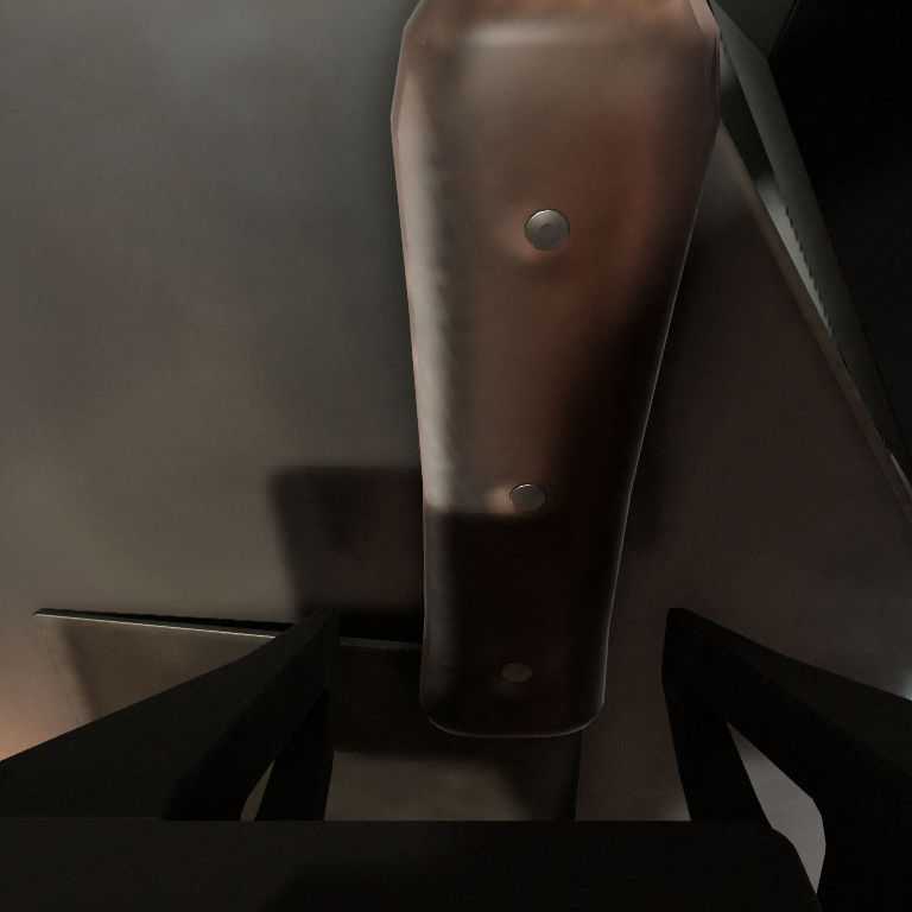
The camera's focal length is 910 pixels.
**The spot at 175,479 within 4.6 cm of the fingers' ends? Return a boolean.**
False

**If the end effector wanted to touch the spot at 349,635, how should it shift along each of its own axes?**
Left 2.8 cm, down 1.0 cm and forward 1.7 cm

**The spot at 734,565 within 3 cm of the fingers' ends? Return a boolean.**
False

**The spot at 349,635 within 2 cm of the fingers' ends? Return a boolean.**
False

